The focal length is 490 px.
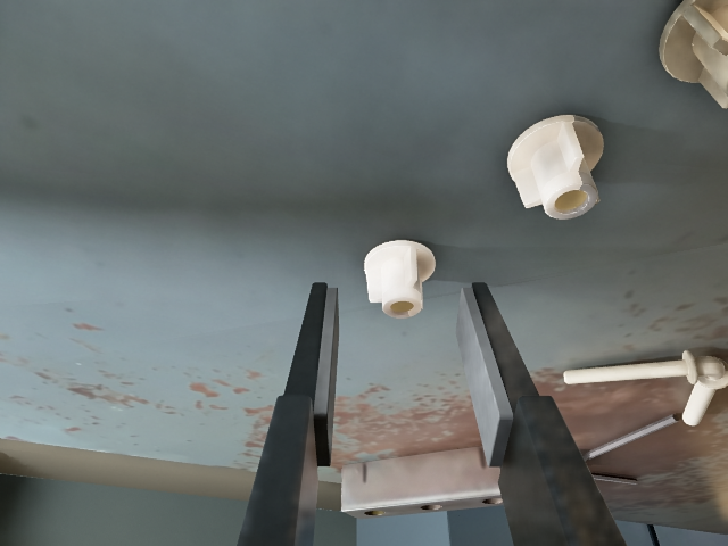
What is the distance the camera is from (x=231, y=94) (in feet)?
0.385

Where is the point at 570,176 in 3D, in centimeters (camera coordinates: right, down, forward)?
(4.9, -2.3, 11.6)

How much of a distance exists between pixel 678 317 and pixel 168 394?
0.239 m

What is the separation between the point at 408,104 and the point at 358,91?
0.49 inches

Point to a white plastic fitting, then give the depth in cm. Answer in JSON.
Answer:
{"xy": [394, 276], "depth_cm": 15.7}

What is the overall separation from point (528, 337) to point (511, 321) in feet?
0.054

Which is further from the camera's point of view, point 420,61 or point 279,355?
point 279,355

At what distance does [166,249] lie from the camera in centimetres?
16.3

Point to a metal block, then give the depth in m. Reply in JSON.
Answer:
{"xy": [443, 486], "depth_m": 0.316}

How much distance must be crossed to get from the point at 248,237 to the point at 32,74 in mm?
69

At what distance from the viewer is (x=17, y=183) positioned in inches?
5.49

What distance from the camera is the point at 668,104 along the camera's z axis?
0.393 ft

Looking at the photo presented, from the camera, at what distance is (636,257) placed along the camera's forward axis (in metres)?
0.167

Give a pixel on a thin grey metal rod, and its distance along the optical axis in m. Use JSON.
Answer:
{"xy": [668, 420], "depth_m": 0.278}

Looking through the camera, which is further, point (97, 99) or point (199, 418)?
point (199, 418)

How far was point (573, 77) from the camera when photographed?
0.114 meters

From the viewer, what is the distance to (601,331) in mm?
206

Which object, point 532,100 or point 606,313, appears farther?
point 606,313

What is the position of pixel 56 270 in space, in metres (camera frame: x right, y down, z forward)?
(-0.107, -0.001, 0.171)

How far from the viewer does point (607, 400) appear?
265 millimetres
